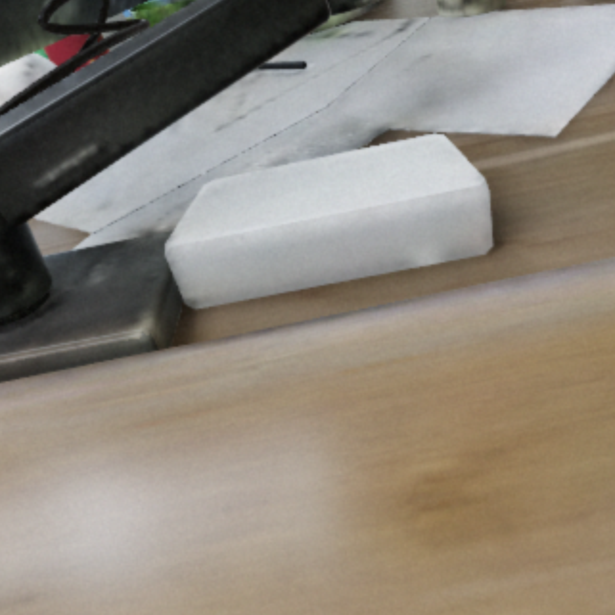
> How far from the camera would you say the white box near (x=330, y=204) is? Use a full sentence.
Along the camera's viewing axis, the white box near (x=330, y=204) is 288 millimetres out.
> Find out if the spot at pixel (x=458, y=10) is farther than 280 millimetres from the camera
yes
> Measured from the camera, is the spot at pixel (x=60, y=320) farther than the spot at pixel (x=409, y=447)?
yes
